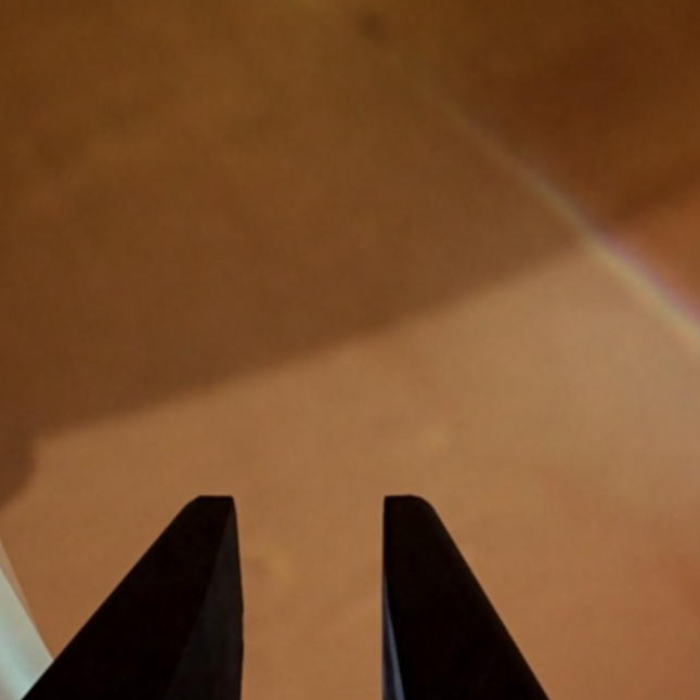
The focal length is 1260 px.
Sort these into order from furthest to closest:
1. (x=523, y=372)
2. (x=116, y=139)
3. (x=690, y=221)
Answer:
(x=523, y=372) → (x=690, y=221) → (x=116, y=139)

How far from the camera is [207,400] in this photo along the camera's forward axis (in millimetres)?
265

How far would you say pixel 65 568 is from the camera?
29.6 cm

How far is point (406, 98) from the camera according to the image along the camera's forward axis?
0.222m

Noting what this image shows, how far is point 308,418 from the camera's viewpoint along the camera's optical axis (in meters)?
0.271

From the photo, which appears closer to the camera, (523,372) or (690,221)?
(690,221)

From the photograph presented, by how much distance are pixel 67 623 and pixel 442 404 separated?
0.111 metres

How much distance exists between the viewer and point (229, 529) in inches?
3.39

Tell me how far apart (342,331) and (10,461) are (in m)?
0.078

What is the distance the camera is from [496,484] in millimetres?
290

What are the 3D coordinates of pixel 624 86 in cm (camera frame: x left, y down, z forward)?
(-4.9, -4.7, 22.4)

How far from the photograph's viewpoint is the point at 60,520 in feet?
0.937

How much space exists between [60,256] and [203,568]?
17.1cm

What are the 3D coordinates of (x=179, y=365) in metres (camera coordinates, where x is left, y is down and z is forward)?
(0.035, 0.003, 0.258)

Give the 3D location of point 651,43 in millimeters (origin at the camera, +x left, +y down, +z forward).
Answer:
(-53, -54, 219)

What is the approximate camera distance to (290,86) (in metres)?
0.219

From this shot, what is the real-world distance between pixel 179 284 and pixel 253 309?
0.62 inches

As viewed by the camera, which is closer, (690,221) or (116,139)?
(116,139)

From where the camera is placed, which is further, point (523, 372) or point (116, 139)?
point (523, 372)

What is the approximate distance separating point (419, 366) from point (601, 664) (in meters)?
0.122

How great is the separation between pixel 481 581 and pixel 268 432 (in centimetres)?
7.5

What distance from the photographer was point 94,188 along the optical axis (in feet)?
0.752

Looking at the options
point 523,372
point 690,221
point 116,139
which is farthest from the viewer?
point 523,372
